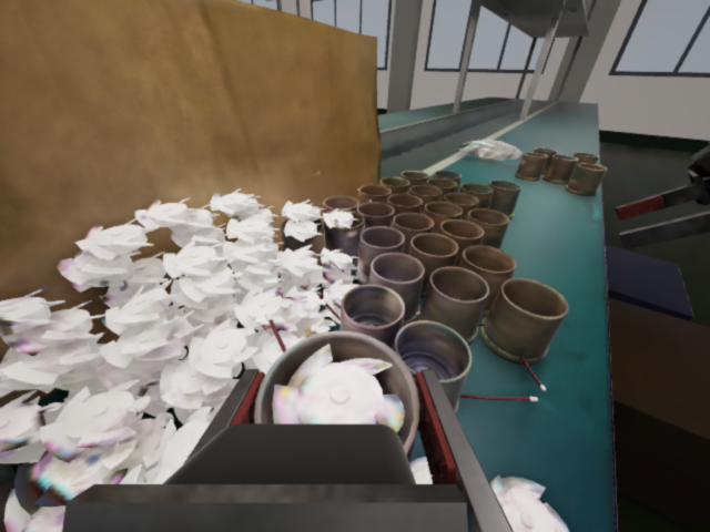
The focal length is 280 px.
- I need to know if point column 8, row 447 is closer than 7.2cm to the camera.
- no
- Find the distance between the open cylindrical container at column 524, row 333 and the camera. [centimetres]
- 25.3cm
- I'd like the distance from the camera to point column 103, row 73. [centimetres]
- 21.4cm
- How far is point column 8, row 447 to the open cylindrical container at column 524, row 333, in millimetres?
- 355mm
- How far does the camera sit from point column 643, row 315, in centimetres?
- 92.4cm
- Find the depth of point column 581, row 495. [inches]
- 7.4in
